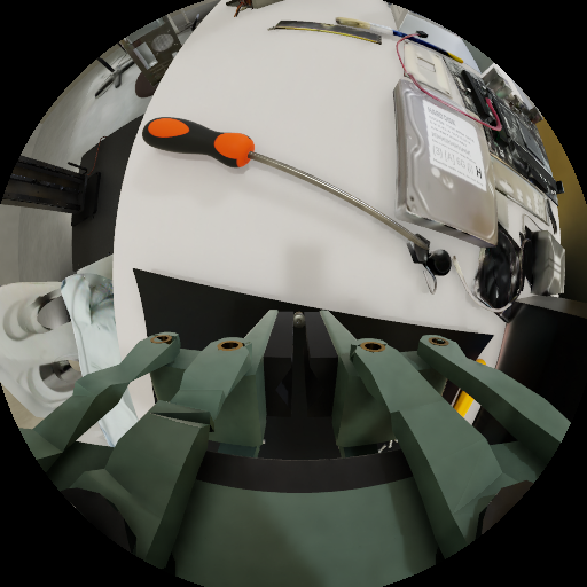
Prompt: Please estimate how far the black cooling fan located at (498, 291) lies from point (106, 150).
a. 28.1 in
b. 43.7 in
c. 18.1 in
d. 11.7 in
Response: b

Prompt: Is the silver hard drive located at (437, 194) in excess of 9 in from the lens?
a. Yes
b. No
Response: b

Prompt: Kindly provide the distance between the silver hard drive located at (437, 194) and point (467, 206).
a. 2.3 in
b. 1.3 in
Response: b

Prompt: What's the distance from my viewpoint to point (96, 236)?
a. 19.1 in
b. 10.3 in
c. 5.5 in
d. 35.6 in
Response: a

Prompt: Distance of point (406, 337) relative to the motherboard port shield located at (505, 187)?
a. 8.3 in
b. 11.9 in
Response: a

